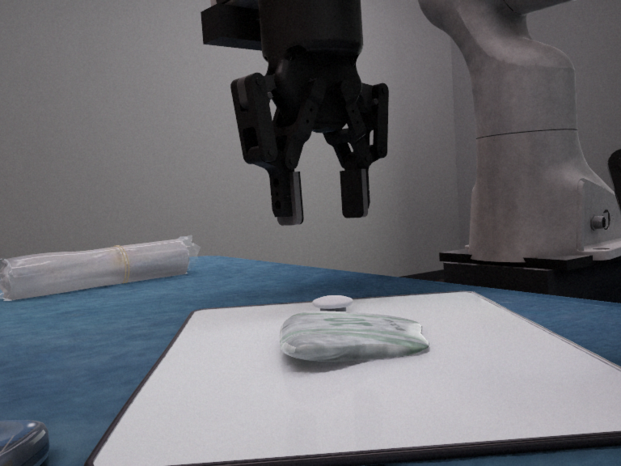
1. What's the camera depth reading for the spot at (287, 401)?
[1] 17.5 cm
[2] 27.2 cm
2
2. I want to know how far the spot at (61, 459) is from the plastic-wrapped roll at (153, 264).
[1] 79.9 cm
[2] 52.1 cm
2
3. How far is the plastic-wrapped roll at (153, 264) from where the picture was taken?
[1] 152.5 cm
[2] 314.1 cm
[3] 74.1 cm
3
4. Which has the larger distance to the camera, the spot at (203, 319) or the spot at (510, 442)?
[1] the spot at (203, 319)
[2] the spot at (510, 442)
1
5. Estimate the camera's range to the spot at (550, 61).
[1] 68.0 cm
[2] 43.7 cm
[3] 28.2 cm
1
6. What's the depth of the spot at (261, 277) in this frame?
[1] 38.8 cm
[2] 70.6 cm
2
